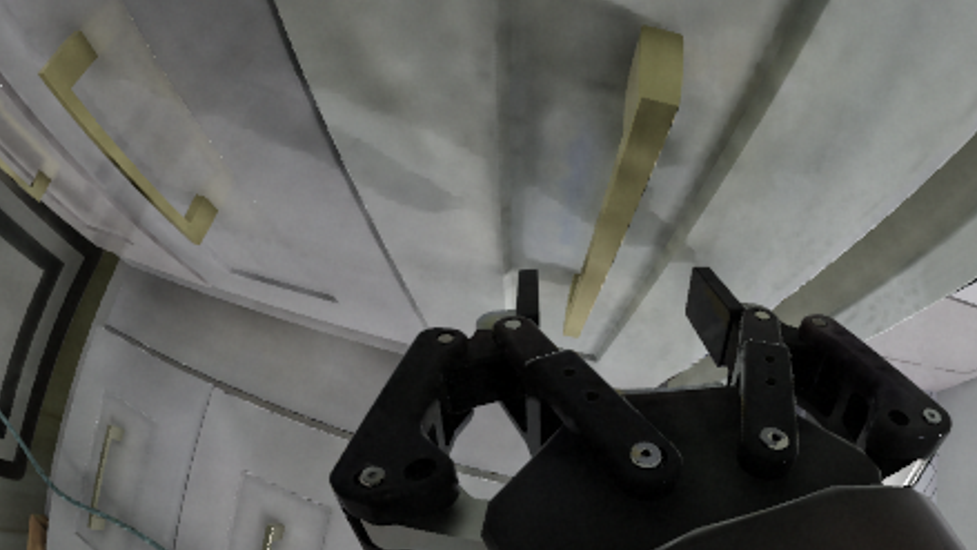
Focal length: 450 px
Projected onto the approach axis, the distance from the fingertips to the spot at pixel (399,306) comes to 112mm.
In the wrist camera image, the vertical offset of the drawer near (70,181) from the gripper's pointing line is 53mm up.
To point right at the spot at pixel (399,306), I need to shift 119mm to the left and 68mm down.
